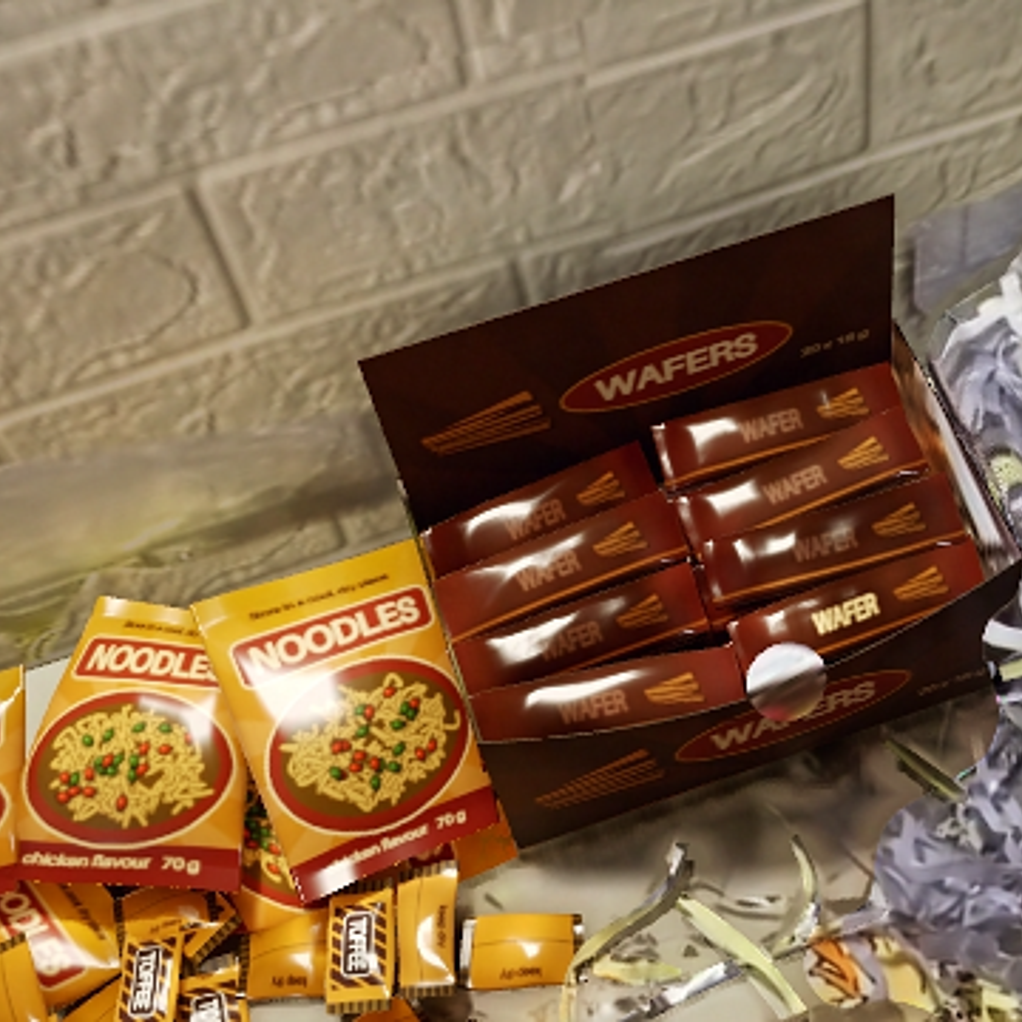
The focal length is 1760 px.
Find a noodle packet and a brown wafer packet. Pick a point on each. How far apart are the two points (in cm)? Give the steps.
Noodle packet: at (106, 739), depth ≈ 69.1 cm
Brown wafer packet: at (461, 552), depth ≈ 71.7 cm
Gap in the image plane ≈ 15.4 cm
Depth gap = 71.7 - 69.1 = 2.6 cm
Distance = sqrt(gap in the image plane^2 + depth gap^2) = sqrt(15.4^2 + 2.6^2) = 15.6 cm
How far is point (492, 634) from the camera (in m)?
0.702
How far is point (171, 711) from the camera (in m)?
0.693
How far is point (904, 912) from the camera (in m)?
0.693
